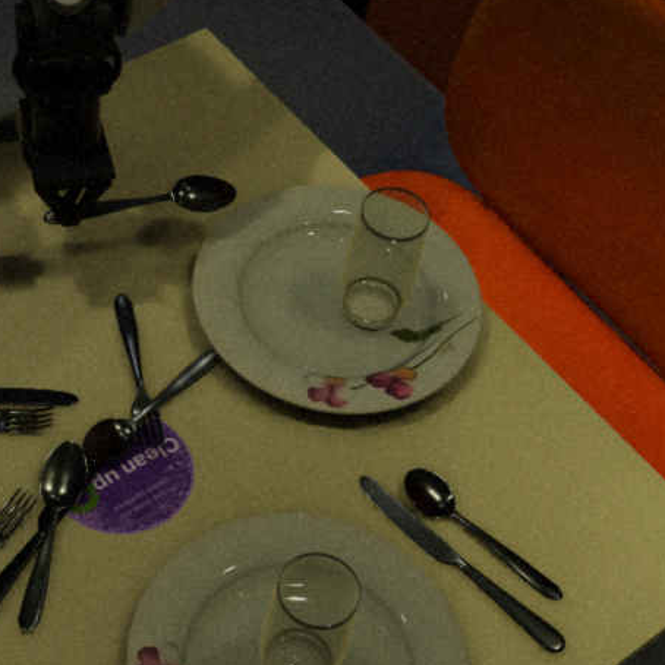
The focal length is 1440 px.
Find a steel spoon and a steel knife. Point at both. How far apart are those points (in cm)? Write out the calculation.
Steel spoon: pixel (218, 192), depth ~ 133.3 cm
Steel knife: pixel (428, 541), depth ~ 122.7 cm
Gap across the image ~ 36.5 cm
Depth gap = 133.3 - 122.7 = 10.6 cm
Distance = sqrt(gap across the image**2 + depth gap**2) = sqrt(36.5**2 + 10.6**2) = 38.0 cm
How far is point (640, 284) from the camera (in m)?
1.680
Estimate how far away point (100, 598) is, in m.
1.171
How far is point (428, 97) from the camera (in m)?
2.653
